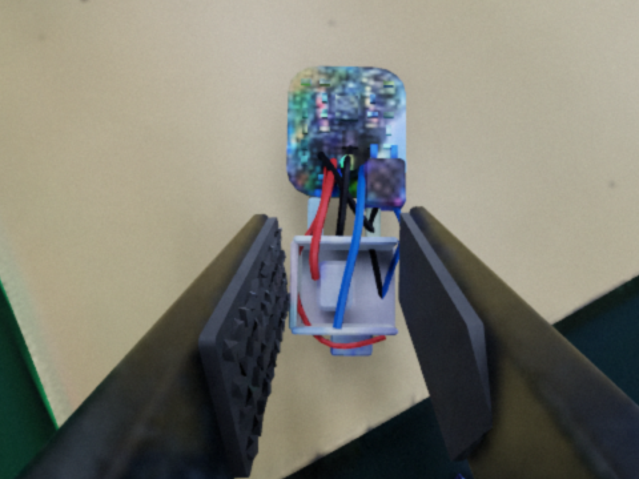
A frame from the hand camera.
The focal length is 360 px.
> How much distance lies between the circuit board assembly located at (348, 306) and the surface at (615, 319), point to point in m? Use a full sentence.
The real-world distance between the circuit board assembly located at (348, 306) and the surface at (615, 319) is approximately 0.139 meters.
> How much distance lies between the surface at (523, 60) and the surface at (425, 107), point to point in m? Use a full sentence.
The real-world distance between the surface at (523, 60) and the surface at (425, 107) is approximately 0.051 meters.
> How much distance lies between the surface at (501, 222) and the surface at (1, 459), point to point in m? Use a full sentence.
The real-world distance between the surface at (501, 222) and the surface at (1, 459) is approximately 0.241 meters.
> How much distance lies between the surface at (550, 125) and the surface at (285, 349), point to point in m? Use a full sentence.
The real-world distance between the surface at (550, 125) and the surface at (285, 349) is approximately 0.154 meters.
